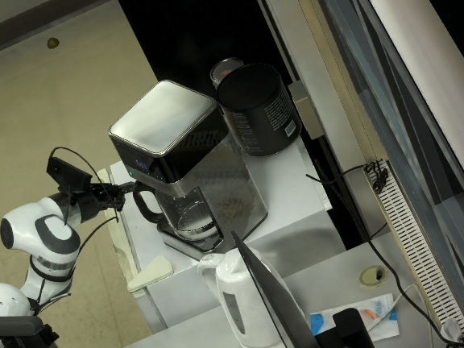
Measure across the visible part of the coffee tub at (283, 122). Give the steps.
Physical size ≈ 15.7 cm
Edges: (236, 137), (295, 109)
Apparent size = √((295 − 236)² + (137 − 109)²) = 65 px
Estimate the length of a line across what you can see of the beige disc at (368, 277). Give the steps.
Physical size ≈ 7.1 cm
Edges: (357, 277), (387, 277)
Apparent size = 387 − 357 = 30 px
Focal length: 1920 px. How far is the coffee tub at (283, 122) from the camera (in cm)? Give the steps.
Distance from the camera = focal length × physical size / apparent size = 1920 × 15.7 / 65 = 463.8 cm
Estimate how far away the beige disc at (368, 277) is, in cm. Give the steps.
Distance from the camera = focal length × physical size / apparent size = 1920 × 7.1 / 30 = 454.4 cm
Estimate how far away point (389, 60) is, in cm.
290.5
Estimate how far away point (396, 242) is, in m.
4.280
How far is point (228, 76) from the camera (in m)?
4.630
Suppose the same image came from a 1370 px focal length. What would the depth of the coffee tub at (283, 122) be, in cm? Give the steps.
Distance from the camera = focal length × physical size / apparent size = 1370 × 15.7 / 65 = 330.9 cm
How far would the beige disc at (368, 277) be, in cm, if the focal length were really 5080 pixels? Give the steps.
Distance from the camera = focal length × physical size / apparent size = 5080 × 7.1 / 30 = 1202.3 cm
